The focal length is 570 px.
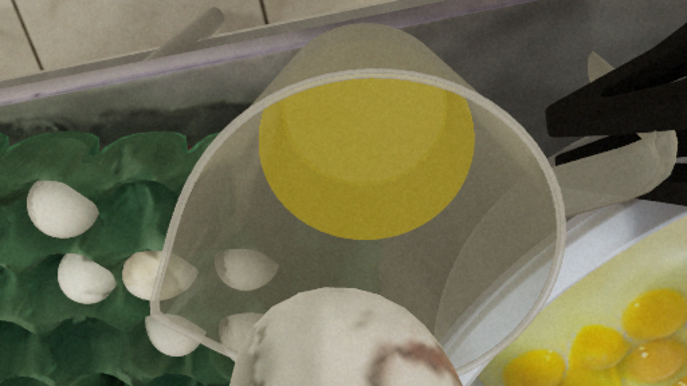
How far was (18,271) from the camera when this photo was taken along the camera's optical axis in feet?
1.114

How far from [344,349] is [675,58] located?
12.1 cm

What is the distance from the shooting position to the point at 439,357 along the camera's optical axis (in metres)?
0.101

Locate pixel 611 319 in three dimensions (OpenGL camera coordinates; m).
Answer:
(0.194, -0.092, -0.417)

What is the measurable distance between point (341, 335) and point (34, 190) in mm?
297

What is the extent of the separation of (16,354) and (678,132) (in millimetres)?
418

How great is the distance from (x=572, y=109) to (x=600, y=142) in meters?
0.022

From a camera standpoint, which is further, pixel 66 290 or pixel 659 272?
pixel 659 272

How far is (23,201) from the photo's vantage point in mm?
339

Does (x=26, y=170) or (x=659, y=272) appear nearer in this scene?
(x=26, y=170)

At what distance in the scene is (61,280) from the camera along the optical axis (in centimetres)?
35.7

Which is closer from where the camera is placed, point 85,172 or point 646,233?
point 646,233

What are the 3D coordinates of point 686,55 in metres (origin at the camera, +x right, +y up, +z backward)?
(0.090, 0.036, -0.151)

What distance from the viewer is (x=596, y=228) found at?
20.9 centimetres

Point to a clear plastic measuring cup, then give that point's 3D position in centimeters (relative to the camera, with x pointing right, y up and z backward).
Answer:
[481,215], at (4.6, -0.7, -19.3)

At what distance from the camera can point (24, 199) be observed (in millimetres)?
340

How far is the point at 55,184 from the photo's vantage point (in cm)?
33.2

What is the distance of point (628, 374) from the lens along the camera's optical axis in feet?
1.447
